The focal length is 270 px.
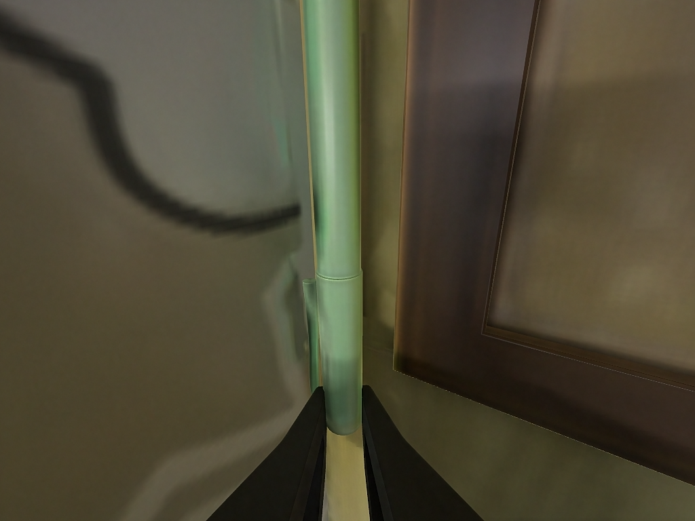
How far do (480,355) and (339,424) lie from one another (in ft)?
0.17

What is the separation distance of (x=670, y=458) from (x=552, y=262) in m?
0.05

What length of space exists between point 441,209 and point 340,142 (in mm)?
31

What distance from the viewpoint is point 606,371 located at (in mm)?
62

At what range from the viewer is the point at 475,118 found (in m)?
0.06

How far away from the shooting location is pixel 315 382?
0.325 feet

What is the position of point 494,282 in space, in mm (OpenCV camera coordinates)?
(40, 6, 74)

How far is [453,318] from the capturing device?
3.09 inches

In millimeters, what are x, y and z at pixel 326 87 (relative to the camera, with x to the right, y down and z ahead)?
(-5, -39, 61)

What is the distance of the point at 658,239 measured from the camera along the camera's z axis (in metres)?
0.06

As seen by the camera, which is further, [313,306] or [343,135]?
[313,306]

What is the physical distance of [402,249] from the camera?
0.08 meters

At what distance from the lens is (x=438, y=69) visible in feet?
0.21

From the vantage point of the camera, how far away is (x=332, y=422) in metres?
0.10

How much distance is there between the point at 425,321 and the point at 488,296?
0.065ft

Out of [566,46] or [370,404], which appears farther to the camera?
[370,404]
